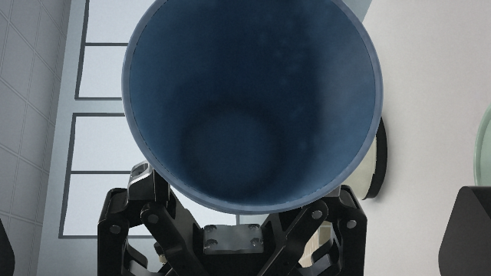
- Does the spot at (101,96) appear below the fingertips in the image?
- No.
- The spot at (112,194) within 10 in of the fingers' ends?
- Yes
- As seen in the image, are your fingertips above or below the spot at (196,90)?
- In the image, the fingertips are below the spot at (196,90).
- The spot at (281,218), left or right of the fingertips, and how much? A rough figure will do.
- About 1 in to the right.
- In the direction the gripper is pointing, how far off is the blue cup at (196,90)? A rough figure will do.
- Estimated 4 in.
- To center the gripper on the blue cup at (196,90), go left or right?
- Confirmed: left.
